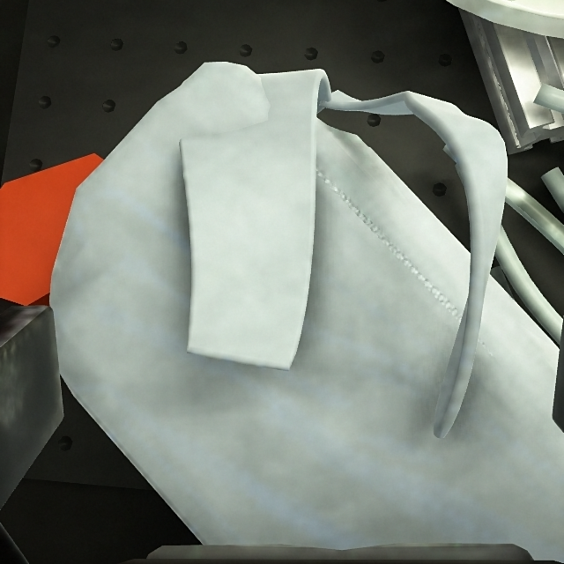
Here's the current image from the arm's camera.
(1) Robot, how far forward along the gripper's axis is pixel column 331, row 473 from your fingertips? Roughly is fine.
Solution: Around 1 cm forward.
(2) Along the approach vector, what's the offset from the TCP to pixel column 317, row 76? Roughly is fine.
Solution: Estimated 4 cm.
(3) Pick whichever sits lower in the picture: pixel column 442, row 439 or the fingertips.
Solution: In the picture, pixel column 442, row 439 appears lower than the fingertips.
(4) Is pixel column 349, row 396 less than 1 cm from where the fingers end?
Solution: nope
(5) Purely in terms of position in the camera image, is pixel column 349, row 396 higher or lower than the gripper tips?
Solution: In the camera image, pixel column 349, row 396 appears lower than the gripper tips.
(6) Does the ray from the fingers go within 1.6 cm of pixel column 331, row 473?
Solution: nope
